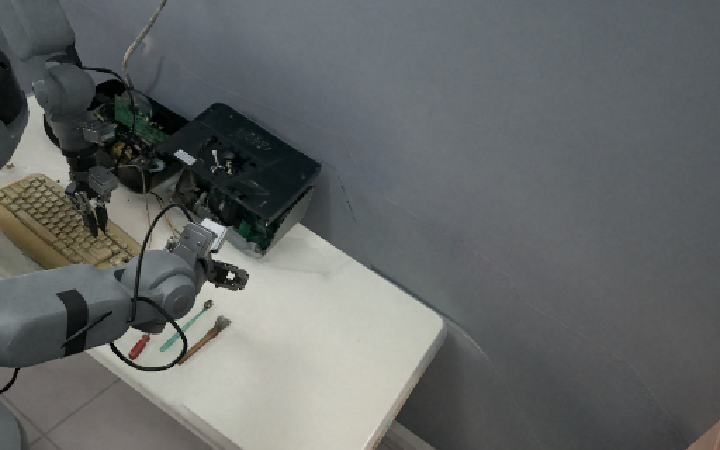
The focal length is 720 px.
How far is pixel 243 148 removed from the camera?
1.64 meters

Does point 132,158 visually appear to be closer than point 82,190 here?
No

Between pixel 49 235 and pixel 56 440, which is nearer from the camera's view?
pixel 49 235

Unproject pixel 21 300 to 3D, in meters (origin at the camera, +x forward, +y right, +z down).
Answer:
(0.795, -0.372, 0.083)

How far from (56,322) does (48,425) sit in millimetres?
1118

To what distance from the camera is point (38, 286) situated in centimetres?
82.8

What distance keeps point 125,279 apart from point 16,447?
0.75 meters

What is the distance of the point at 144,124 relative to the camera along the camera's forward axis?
174.9 cm

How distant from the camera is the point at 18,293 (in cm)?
80.6

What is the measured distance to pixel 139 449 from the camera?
1790 mm

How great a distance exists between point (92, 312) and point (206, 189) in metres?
0.90

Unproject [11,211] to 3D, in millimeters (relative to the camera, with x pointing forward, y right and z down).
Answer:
(1508, -726, -28)

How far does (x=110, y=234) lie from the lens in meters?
1.53

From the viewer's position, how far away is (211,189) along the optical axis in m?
1.63

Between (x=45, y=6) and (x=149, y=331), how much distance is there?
68.9 centimetres

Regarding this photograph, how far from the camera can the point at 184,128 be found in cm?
162.3

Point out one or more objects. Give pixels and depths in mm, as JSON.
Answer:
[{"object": "black plastic cover", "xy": [260, 172], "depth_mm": 1607}, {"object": "brown handled brush", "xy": [221, 321], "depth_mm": 1480}]

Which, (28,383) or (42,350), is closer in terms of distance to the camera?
(42,350)
